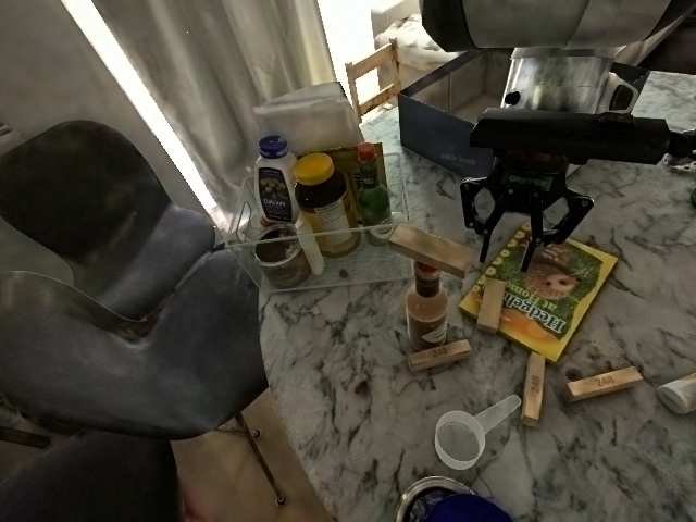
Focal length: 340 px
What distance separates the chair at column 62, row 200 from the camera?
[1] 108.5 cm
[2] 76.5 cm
[1] 108.5 cm

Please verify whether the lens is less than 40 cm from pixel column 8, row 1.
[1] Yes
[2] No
[2] No

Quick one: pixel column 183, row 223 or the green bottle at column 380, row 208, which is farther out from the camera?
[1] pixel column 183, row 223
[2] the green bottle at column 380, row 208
[1] pixel column 183, row 223

